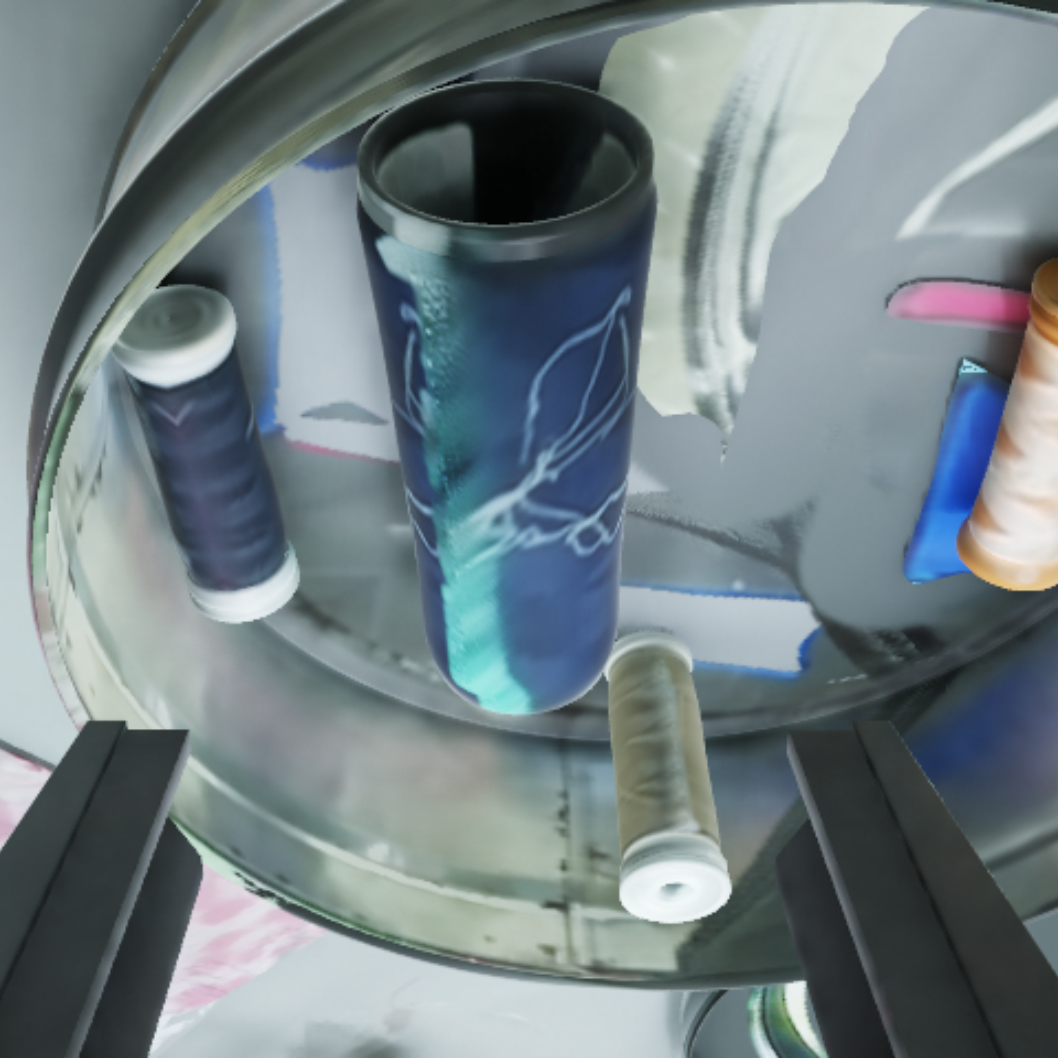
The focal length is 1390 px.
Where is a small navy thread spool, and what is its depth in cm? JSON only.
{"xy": [166, 371], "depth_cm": 20.6}
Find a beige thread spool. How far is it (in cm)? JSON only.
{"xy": [684, 816], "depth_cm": 24.3}
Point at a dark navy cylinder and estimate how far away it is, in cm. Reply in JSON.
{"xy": [479, 258], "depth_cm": 17.1}
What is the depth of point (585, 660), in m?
0.23
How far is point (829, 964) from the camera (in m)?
0.15
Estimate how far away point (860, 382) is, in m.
0.23
